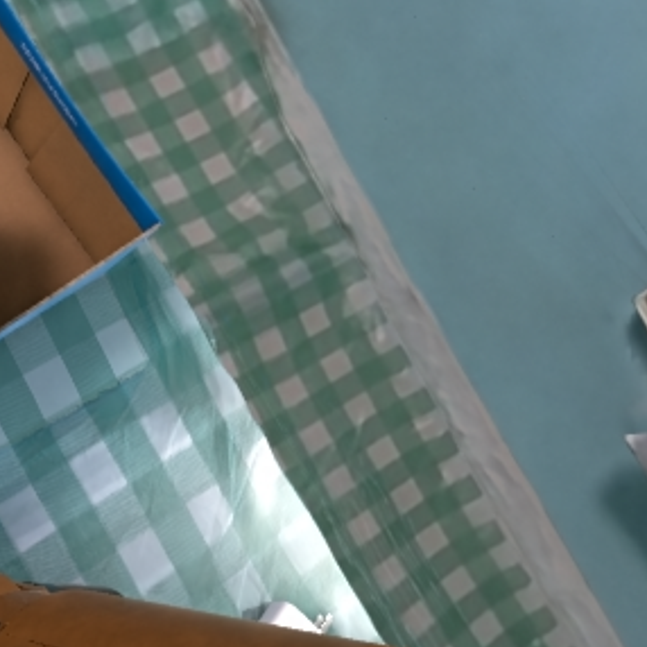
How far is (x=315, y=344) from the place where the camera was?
3.846ft

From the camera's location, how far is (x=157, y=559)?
660 mm

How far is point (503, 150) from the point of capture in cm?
103.0

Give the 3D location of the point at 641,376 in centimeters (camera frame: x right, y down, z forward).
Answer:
(31.6, 5.6, 102.8)

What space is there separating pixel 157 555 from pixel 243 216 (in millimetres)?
589

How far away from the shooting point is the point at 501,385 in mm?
1183

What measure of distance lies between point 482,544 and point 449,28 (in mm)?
608

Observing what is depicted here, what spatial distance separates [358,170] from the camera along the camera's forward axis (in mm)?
1202

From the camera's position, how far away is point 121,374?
26.81 inches

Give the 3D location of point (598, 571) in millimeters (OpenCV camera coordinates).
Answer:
(323, 299, 1199)

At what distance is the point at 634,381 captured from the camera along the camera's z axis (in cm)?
103.7

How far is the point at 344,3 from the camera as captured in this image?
1.100 meters

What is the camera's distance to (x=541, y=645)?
121.0cm

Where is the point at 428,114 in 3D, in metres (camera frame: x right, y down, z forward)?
(0.110, -0.227, 1.081)
